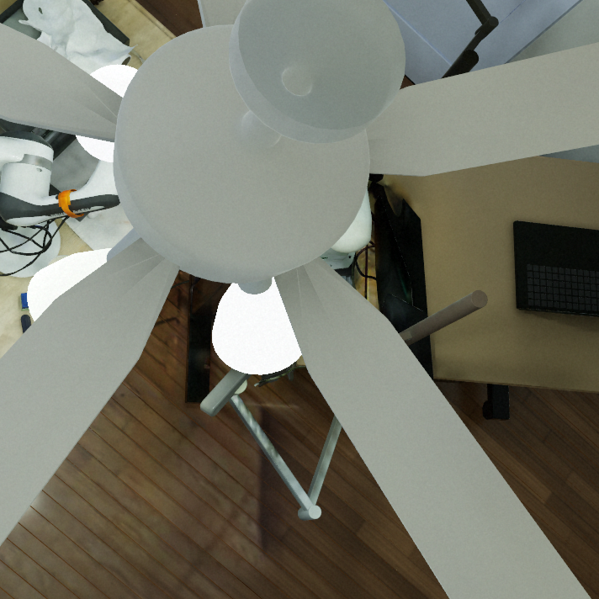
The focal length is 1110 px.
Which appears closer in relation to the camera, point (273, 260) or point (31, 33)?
point (273, 260)

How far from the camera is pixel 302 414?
11.717 ft

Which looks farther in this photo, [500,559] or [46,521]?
[46,521]

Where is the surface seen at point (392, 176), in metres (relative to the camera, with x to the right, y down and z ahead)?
(0.242, -0.321, 2.894)

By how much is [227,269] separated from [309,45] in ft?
0.764

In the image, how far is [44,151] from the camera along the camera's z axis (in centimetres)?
220.1

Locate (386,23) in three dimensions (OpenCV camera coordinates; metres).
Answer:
(0.072, -0.228, 0.918)

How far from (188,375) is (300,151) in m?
2.341

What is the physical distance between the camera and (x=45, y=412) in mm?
1036

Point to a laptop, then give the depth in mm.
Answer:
[571, 277], 2970 mm

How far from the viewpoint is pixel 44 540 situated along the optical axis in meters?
3.240

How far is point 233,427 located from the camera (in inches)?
137.42

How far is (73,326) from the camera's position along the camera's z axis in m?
1.069

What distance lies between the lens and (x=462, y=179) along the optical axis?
295.6 cm

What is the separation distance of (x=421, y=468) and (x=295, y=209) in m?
0.300

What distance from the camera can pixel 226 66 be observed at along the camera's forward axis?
42.39 inches

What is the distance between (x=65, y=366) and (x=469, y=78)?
0.557 meters

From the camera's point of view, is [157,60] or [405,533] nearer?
[157,60]
